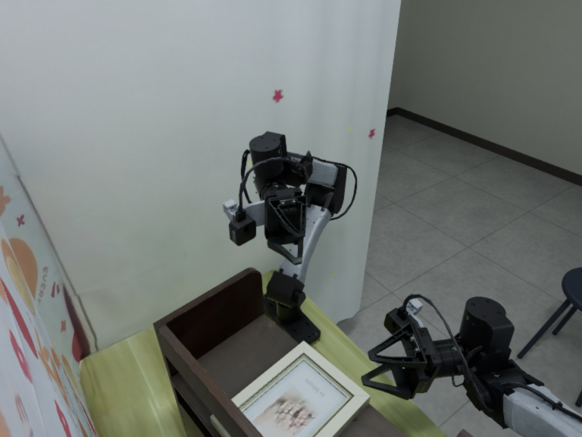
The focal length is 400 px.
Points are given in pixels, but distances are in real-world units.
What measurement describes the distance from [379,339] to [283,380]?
140.9 centimetres

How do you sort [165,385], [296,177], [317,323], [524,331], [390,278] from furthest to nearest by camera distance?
[390,278] → [524,331] → [317,323] → [165,385] → [296,177]

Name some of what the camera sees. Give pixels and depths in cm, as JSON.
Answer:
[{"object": "stool", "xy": [568, 286], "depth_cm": 158.0}]

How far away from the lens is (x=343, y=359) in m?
0.985

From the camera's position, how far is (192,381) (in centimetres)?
55.6

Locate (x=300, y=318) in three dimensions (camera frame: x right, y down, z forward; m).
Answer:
(0.025, 0.261, 1.051)

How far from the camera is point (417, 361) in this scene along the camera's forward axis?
0.602 m

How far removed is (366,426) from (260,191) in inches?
16.76

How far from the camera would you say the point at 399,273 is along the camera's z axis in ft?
7.605

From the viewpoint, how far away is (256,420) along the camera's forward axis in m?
0.585

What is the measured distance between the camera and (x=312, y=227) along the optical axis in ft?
3.303

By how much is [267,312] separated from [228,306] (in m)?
0.436

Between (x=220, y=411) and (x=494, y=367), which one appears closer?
(x=220, y=411)

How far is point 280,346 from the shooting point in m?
0.707

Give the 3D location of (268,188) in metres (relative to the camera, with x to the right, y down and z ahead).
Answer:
(-0.041, -0.055, 0.736)

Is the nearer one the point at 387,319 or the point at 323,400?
the point at 323,400

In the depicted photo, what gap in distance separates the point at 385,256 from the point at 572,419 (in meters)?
1.978

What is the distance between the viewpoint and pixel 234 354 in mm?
693
